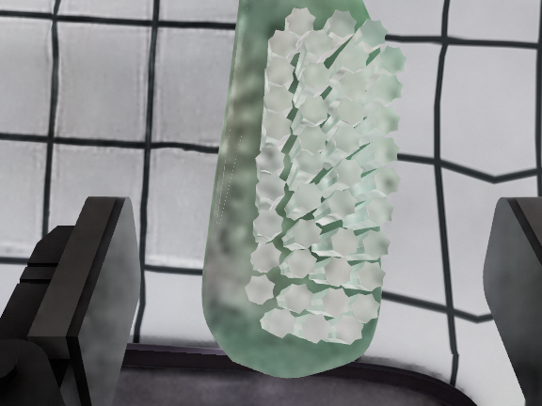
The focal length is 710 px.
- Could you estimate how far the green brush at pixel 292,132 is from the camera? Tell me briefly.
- Looking through the camera, the green brush at pixel 292,132 is about 13.7 centimeters away.
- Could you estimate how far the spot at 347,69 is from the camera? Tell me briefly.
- Looking through the camera, the spot at 347,69 is about 12.5 centimeters away.
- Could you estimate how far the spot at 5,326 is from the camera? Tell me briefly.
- Looking through the camera, the spot at 5,326 is about 10.0 centimeters away.
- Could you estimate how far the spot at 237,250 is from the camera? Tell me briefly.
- Looking through the camera, the spot at 237,250 is about 13.7 centimeters away.
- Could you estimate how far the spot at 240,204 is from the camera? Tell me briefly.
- Looking through the camera, the spot at 240,204 is about 13.7 centimeters away.
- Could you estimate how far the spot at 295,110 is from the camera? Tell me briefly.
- Looking through the camera, the spot at 295,110 is about 13.7 centimeters away.
